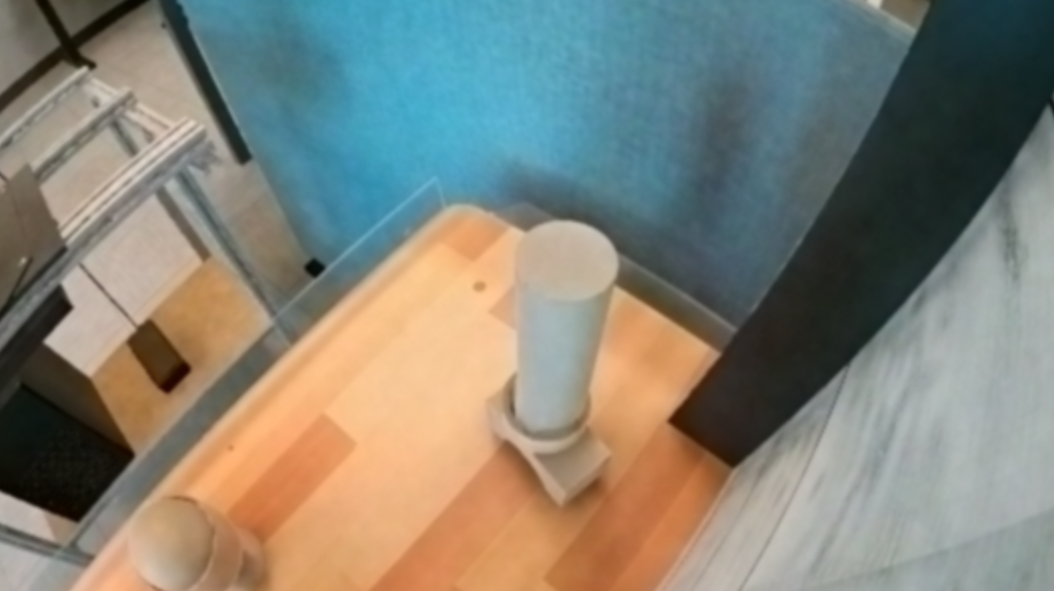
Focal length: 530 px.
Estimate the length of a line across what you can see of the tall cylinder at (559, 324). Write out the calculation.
True size ≈ 2.7 cm
Edge pixels: (514, 324), (605, 324)
Apparent size = 605 − 514 = 91 px
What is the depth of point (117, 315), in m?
1.091
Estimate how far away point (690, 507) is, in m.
0.241
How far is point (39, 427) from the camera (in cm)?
53.3
